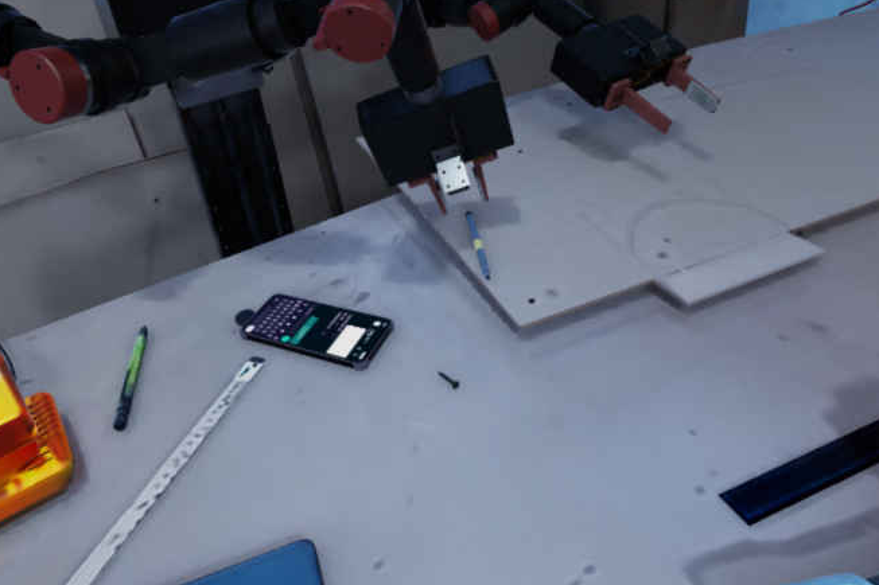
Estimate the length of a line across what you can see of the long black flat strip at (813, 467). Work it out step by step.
True size ≈ 3.1 cm
Opposite edges: (807, 453), (824, 489)
Size in the image = √((824 − 807)² + (489 − 453)²) = 40 px
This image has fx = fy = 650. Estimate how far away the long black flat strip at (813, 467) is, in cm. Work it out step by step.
Distance = focal length × true size / size in the image = 650 × 3.1 / 40 = 50.4 cm
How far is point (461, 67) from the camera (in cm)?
64.0
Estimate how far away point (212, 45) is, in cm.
55.7
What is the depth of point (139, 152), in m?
1.450
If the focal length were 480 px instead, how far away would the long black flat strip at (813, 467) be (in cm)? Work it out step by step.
Distance = focal length × true size / size in the image = 480 × 3.1 / 40 = 37.2 cm
